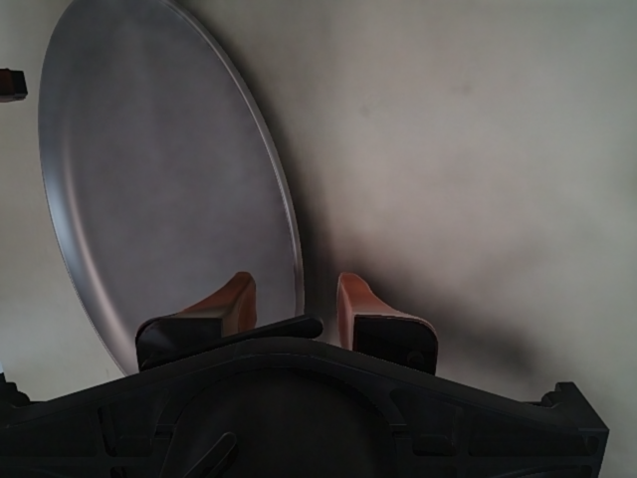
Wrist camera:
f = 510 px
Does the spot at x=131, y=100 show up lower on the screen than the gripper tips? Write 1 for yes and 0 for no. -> 0.
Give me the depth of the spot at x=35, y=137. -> The depth is 16.2 inches.
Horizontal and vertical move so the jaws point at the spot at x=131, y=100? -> Translate 3.9 inches left and 2.7 inches up.
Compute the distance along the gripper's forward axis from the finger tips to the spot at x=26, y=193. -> Around 9.8 inches forward.
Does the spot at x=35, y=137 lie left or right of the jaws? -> Confirmed: left.
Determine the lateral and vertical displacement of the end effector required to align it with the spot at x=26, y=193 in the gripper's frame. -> It's 9.9 inches left and 1.1 inches down.
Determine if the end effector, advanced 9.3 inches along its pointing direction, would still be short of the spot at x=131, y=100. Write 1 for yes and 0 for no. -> 0
